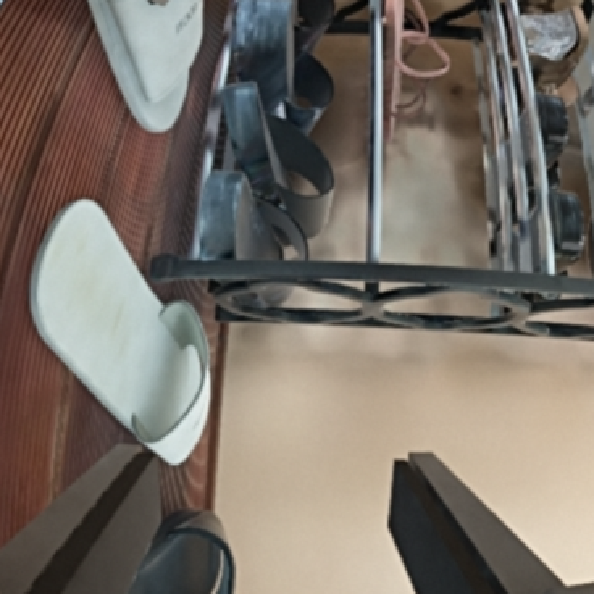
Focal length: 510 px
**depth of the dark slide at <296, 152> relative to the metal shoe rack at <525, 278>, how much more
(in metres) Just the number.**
0.236

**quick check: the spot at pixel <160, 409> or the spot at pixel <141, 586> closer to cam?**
spot at pixel <141, 586>

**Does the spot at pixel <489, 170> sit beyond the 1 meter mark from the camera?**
no

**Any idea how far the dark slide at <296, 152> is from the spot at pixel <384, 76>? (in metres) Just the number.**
0.144

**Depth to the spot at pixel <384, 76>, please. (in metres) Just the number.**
0.508

